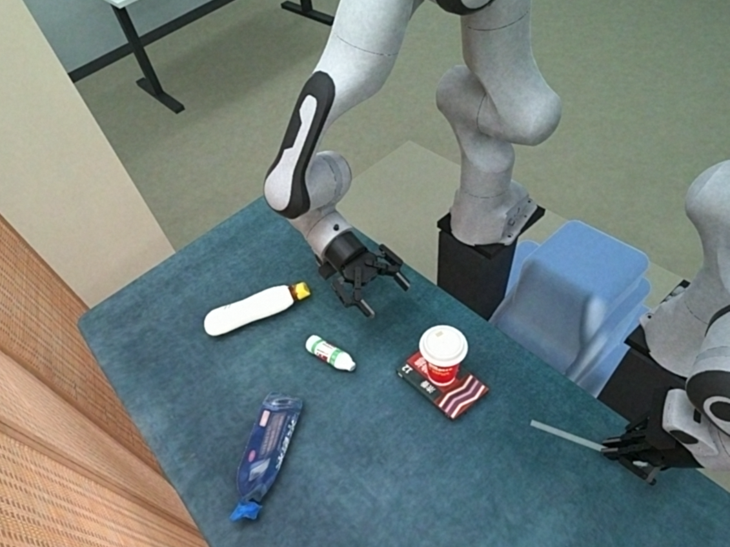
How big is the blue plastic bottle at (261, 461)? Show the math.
Real size ≈ 21.9 cm
Opposite edges: (245, 505), (286, 394)
Size in the image = √((286 − 245)² + (505 − 394)²) = 118 px
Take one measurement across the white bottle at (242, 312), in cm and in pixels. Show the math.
Real size ≈ 23.1 cm
Opposite edges: (204, 327), (296, 291)
Size in the image = √((296 − 204)² + (327 − 291)²) = 99 px
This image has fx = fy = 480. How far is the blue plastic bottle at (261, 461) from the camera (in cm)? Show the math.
Depth = focal length × real size / size in the image = 480 × 21.9 / 118 = 89.1 cm
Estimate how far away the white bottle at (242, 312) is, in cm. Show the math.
Depth = focal length × real size / size in the image = 480 × 23.1 / 99 = 112.0 cm
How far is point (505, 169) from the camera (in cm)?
101.3
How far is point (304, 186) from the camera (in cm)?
83.1
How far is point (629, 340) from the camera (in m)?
0.957
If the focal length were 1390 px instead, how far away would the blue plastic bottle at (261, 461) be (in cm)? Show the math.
Depth = focal length × real size / size in the image = 1390 × 21.9 / 118 = 258.0 cm
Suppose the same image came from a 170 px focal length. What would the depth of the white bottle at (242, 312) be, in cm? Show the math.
Depth = focal length × real size / size in the image = 170 × 23.1 / 99 = 39.7 cm
